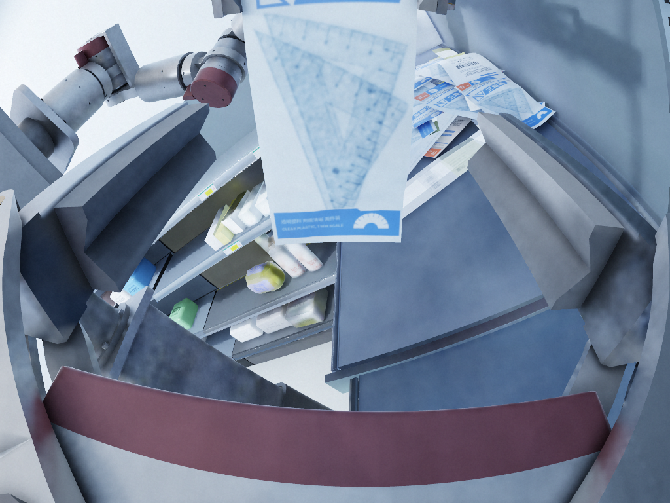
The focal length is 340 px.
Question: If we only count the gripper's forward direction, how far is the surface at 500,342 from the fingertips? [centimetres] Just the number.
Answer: 2.6

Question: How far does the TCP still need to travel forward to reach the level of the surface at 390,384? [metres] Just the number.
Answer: 0.024

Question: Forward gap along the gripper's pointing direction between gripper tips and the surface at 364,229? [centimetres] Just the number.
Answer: 4.9

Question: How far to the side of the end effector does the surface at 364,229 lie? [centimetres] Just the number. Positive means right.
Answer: +1.2

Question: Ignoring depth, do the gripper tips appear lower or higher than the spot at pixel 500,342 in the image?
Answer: higher

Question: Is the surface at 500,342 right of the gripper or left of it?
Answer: right

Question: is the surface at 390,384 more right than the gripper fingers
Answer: yes

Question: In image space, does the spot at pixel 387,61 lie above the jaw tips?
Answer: yes

